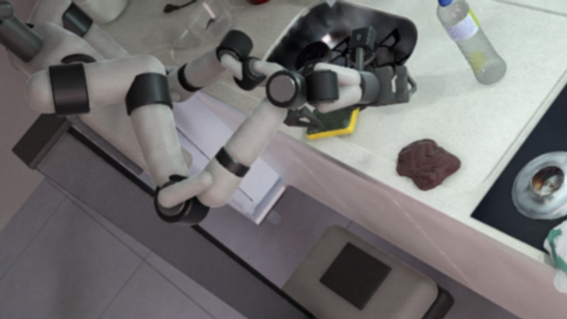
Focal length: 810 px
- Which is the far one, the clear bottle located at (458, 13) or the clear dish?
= clear dish
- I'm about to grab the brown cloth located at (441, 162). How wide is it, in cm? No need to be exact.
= 9
